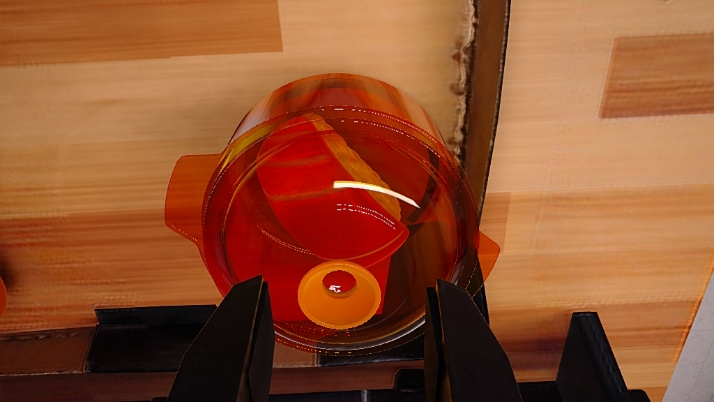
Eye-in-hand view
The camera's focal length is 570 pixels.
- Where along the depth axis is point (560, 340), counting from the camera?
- around 0.260 meters
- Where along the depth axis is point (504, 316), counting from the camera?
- around 0.251 meters
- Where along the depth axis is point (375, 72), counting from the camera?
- around 0.188 meters
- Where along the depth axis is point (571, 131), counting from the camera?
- around 0.202 meters
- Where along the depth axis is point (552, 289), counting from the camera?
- around 0.243 meters
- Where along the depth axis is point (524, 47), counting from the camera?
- around 0.185 meters
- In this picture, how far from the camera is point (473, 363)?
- around 0.116 meters
